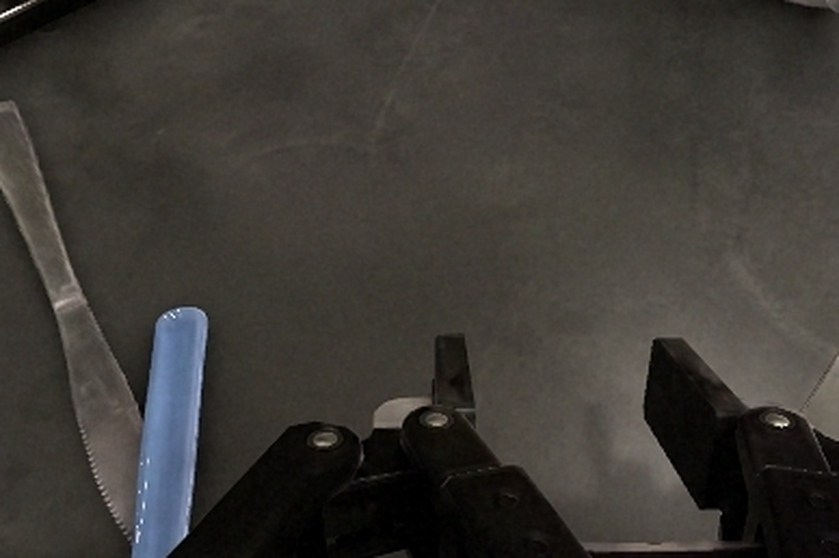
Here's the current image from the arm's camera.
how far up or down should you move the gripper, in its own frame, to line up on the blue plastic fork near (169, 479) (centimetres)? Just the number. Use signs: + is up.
-4.9
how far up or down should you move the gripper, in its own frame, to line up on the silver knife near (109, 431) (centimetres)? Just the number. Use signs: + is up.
-4.2
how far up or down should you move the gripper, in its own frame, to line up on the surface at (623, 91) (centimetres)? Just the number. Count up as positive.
+4.8
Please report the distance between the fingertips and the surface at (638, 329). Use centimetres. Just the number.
9.3
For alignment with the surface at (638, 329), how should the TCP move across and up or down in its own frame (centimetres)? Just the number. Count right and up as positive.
[+4.5, -2.4]
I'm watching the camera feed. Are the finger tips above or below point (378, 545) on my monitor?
above
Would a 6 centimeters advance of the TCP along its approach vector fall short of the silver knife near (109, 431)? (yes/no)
no
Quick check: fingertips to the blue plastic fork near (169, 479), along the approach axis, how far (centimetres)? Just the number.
3.0
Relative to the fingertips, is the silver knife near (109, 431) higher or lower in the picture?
lower
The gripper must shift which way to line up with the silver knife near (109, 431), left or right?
left
